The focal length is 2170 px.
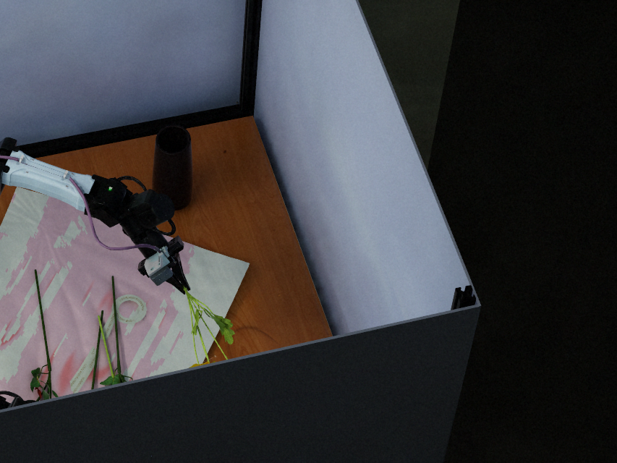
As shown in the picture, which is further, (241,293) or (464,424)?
(464,424)

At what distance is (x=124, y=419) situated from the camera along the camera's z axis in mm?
3620

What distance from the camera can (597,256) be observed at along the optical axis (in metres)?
5.823

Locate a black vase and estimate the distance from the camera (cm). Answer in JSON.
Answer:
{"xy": [173, 172], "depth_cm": 475.7}

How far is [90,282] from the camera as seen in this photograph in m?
4.740

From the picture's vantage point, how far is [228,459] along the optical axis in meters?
3.843

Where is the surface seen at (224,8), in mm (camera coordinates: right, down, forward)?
(-187, -497, 4833)

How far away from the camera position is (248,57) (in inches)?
194.84

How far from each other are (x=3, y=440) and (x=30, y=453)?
0.246 feet

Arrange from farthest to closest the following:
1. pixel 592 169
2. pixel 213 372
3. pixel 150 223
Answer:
pixel 592 169
pixel 150 223
pixel 213 372

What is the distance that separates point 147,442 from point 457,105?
258.7 cm

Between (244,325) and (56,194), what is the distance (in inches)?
22.61

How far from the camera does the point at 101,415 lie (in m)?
3.585

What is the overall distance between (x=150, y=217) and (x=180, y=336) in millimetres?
422

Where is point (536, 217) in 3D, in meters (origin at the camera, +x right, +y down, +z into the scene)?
(0.619, -0.038, 5.884)

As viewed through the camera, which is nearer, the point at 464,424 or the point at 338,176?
the point at 338,176

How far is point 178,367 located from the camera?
4.629m

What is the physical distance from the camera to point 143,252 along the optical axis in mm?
4406
